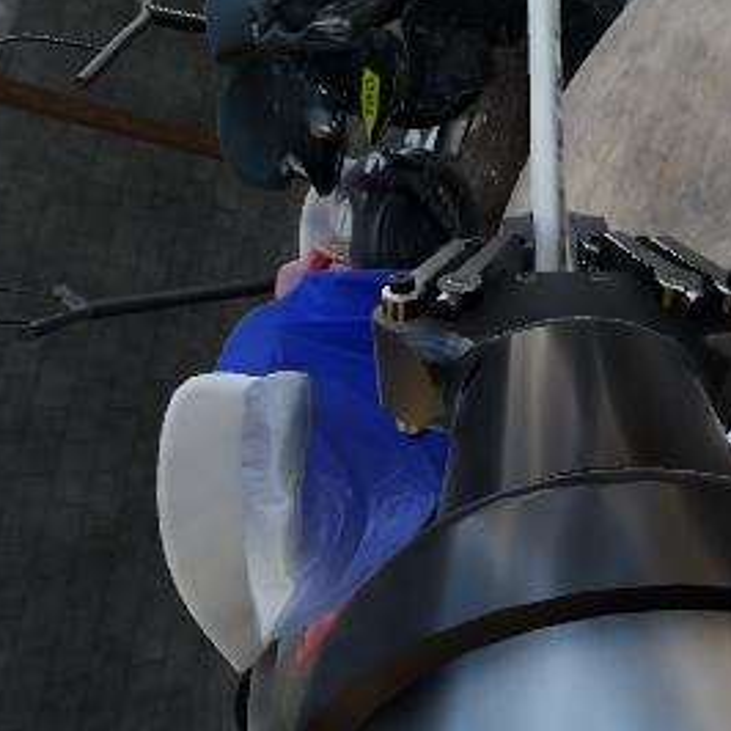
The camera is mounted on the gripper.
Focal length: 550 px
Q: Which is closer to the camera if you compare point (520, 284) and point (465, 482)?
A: point (465, 482)
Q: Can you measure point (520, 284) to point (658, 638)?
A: around 4.1 inches
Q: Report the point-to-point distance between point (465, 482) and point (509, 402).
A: around 0.5 inches
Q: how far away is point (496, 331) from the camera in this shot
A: around 4.5 inches
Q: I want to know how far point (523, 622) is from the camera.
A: around 1.7 inches
